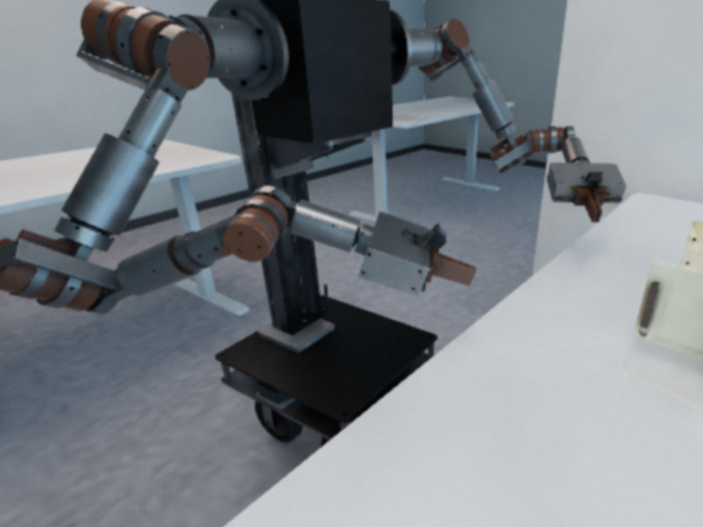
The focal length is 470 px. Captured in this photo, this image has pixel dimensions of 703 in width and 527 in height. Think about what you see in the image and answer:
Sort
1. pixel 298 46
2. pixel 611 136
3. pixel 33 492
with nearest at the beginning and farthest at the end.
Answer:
1. pixel 298 46
2. pixel 611 136
3. pixel 33 492

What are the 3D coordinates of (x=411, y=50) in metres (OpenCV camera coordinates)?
(0.174, -0.526, 1.197)

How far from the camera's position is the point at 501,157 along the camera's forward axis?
1.34m

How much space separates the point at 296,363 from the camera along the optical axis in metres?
1.44

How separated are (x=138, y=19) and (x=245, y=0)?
0.781 feet

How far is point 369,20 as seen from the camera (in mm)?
1086

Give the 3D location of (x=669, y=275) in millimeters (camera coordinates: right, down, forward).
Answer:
(467, 17, 601)

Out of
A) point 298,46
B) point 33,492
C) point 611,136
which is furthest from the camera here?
point 33,492

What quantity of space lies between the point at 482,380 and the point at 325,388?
2.390 feet

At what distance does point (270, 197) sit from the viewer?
0.64m

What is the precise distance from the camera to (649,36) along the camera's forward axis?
4.328ft

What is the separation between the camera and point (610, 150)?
1495 millimetres

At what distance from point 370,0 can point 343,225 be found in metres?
0.68

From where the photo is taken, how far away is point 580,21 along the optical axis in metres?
1.45

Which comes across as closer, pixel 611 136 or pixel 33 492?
pixel 611 136

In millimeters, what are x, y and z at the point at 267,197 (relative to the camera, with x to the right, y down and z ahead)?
(-93, -81, 640)

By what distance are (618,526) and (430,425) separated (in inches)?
9.61

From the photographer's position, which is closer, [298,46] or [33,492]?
[298,46]

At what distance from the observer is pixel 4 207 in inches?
67.51

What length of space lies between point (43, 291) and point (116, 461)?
1.22 metres

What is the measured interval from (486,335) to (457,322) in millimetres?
1559

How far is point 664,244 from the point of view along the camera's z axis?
41.40 inches
